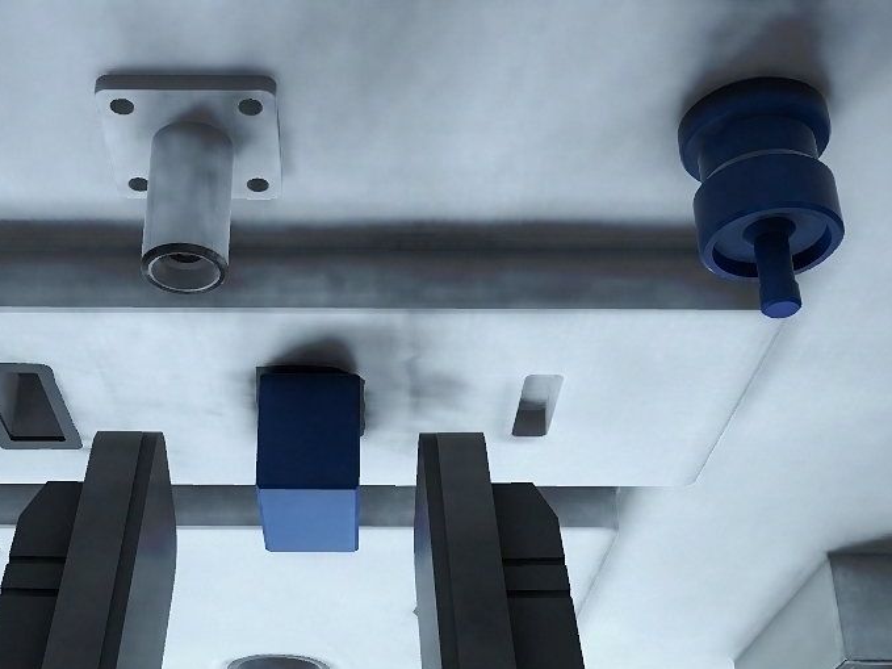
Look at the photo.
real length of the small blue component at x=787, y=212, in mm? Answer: It's about 23 millimeters long.
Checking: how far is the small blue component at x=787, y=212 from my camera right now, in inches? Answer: I'd estimate 5 inches.
